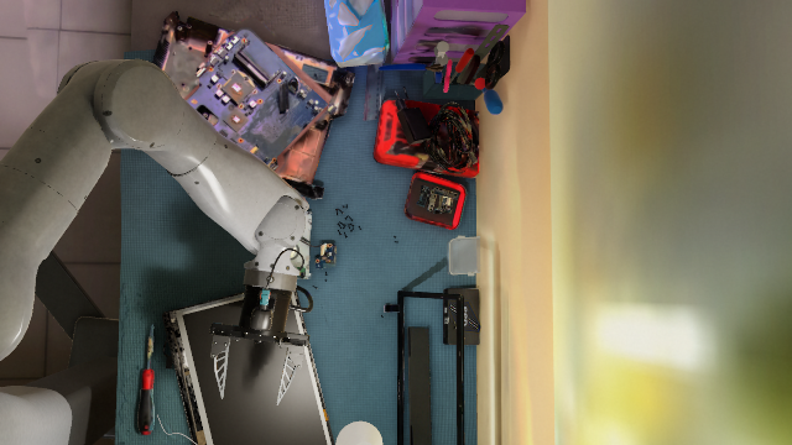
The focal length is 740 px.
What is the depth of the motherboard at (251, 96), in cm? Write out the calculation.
True size ≈ 19.0 cm
Edges: (211, 58), (294, 138)
Size in pixels = √((294 − 211)² + (138 − 58)²) = 115 px
Distance = focal length × true size ÷ size in pixels = 740 × 19.0 ÷ 115 = 122.3 cm
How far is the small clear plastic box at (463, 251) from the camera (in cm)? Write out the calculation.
True size ≈ 6.5 cm
Edges: (463, 236), (463, 274)
Size in pixels = 274 − 236 = 38 px
Distance = focal length × true size ÷ size in pixels = 740 × 6.5 ÷ 38 = 126.6 cm
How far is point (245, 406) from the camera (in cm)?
121.3
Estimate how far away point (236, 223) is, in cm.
100.5
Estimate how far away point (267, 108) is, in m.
1.248
